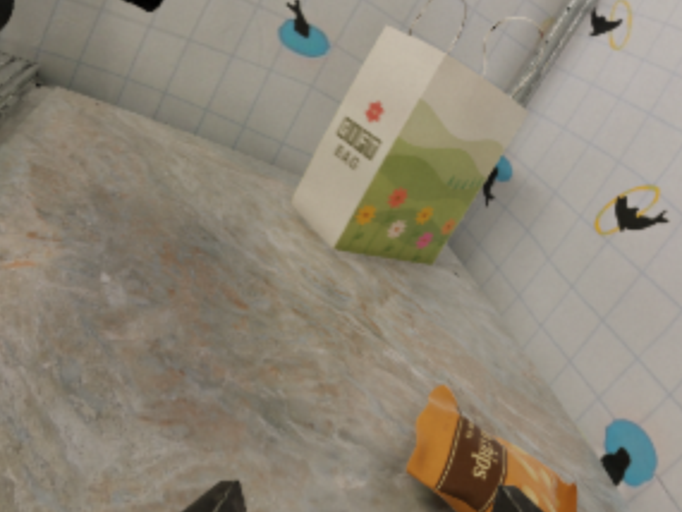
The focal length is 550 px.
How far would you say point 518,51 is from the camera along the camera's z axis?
35.08 inches

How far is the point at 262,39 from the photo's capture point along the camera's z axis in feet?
2.605

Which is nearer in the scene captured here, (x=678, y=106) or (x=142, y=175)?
(x=142, y=175)

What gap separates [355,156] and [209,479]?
452 mm

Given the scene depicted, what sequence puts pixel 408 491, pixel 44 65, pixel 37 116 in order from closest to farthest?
pixel 408 491 → pixel 37 116 → pixel 44 65

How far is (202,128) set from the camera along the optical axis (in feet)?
2.770

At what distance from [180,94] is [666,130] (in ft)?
2.302

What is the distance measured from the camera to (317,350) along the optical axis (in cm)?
46.2

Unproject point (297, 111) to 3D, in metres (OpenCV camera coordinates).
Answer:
(-0.069, -0.233, 0.868)

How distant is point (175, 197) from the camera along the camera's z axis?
0.575 m

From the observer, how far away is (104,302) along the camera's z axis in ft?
1.224

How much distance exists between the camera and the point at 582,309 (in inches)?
27.03

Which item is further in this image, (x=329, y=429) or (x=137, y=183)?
(x=137, y=183)

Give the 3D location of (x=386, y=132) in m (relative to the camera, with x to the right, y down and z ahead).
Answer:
(0.052, -0.143, 0.628)

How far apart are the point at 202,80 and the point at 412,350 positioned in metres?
0.529

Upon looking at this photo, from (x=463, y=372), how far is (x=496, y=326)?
0.631 ft

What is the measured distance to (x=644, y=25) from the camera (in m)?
0.723
